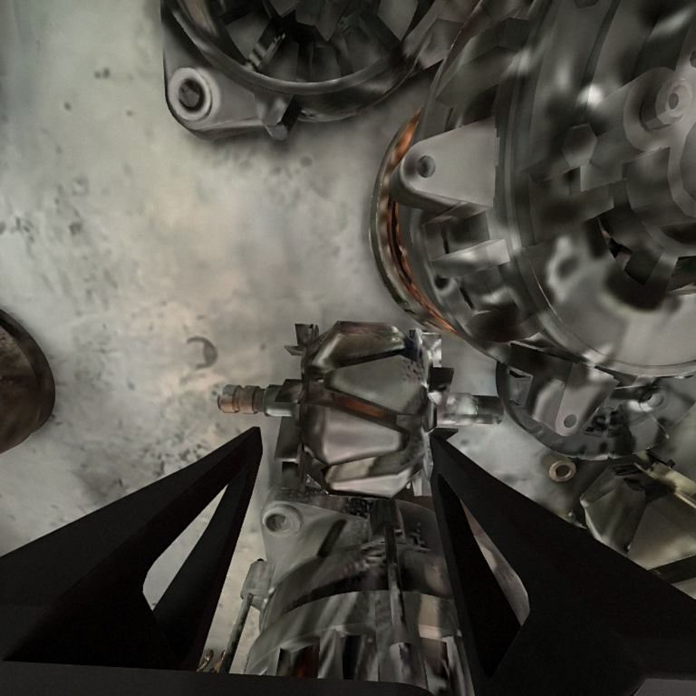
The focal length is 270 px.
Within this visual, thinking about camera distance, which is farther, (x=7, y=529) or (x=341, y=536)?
(x=7, y=529)

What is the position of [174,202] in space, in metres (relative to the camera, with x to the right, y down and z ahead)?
(-0.101, -0.085, 0.159)

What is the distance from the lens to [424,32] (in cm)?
10.5

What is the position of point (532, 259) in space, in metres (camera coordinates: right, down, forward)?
(0.044, -0.021, 0.064)

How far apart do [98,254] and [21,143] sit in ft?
0.217

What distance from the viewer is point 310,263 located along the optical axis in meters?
0.165

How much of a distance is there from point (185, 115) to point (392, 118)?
0.101 metres

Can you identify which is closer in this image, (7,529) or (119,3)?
(119,3)

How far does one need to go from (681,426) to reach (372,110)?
283mm

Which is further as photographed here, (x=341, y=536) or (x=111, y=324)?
(x=111, y=324)

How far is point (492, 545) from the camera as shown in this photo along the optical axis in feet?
0.496

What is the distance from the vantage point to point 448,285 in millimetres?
86

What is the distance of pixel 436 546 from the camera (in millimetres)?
127

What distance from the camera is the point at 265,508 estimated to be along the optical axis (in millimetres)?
138

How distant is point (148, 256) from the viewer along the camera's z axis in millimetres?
168

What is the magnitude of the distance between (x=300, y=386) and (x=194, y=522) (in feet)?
0.670

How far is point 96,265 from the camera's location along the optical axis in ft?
0.560
